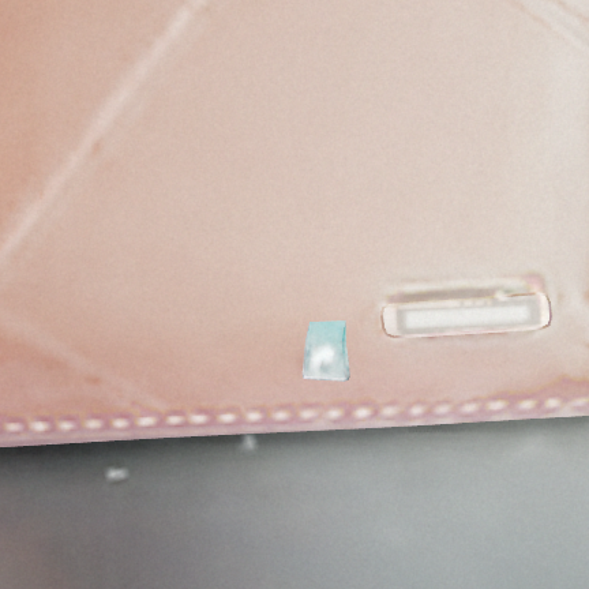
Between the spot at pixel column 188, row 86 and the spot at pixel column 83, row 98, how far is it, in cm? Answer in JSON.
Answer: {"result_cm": 1.4}
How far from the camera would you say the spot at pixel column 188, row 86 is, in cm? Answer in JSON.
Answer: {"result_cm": 16.0}
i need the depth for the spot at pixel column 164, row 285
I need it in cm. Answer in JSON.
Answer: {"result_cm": 16.0}
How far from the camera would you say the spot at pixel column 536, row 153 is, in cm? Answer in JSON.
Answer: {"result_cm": 15.7}
